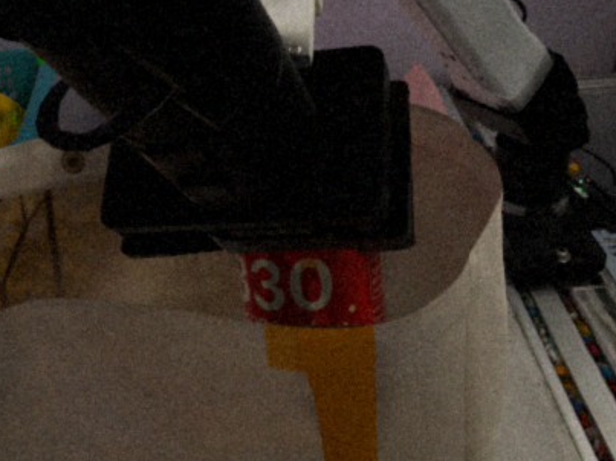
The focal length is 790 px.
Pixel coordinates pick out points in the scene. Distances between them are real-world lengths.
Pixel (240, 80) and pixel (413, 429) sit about 19.6 cm from each other.
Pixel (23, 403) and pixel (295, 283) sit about 11.8 cm from each other.
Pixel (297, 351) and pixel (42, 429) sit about 12.7 cm from each other.
